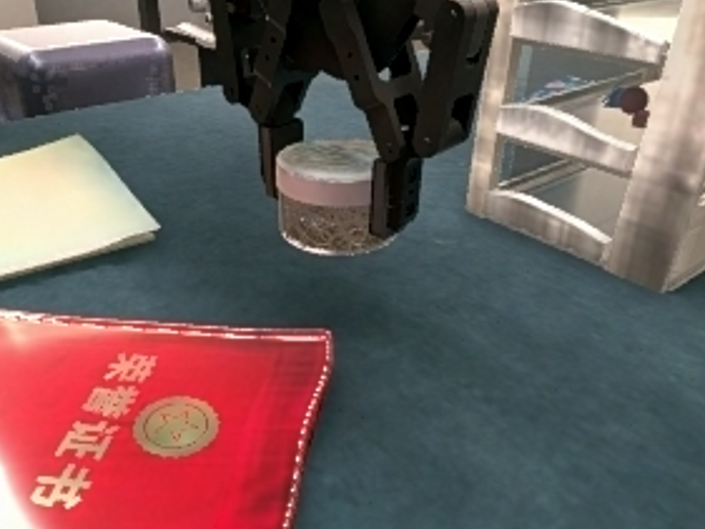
Distance, the red certificate booklet at 66,455 to the organizer at 693,159?
33.1 cm
Can you see whether the organizer at 693,159 or the red certificate booklet at 66,455 is farther from the camera?
The organizer.
Tell me how far into the scene pixel 61,294 sits, measured from the camera.
I'd estimate 38.5 cm.
What's the 3D distance pixel 518,274 to pixel 149,256?
Just about 23.0 cm.
What's the camera's distance to pixel 663,495?
Roughly 26.2 cm from the viewpoint.
Which lies at the greater depth: pixel 573,23 or pixel 568,429?
Pixel 573,23, I'd say.
Estimate, in the real 3D scene, the distance from pixel 222,251 to pixel 573,23.
About 24.9 cm, straight-line.
Pixel 663,495 to pixel 568,429, how far?
I'd say 4.5 cm.
